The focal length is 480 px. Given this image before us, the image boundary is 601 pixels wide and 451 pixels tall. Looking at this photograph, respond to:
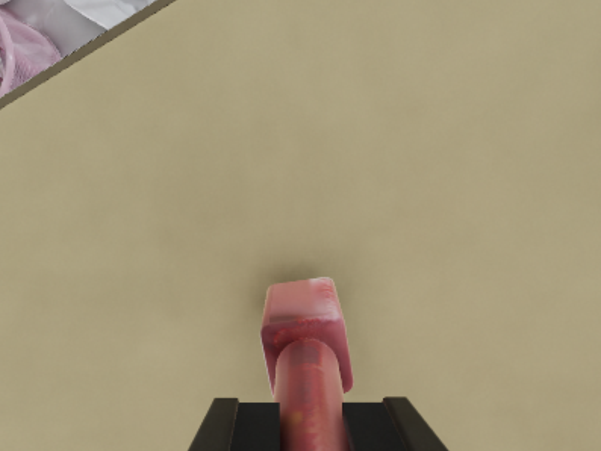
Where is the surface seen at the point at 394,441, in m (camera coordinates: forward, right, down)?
(0.075, 0.014, 0.033)

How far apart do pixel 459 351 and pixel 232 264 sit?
0.286 ft

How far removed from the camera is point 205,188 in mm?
158

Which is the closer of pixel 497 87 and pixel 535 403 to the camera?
pixel 497 87

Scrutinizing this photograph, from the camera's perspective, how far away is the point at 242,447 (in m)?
0.072

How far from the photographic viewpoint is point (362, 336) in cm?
17.1

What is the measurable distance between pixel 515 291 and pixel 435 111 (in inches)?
2.73

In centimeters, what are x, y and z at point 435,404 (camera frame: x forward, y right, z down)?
(17.8, 4.9, 6.6)

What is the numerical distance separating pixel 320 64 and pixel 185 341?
0.340 feet

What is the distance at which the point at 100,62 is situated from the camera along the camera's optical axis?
0.490 feet

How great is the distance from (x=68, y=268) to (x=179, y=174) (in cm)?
5.0

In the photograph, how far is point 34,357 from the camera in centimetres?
16.4

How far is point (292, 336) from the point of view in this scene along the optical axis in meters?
0.113

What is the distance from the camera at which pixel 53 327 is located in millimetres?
162

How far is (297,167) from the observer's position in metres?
0.159
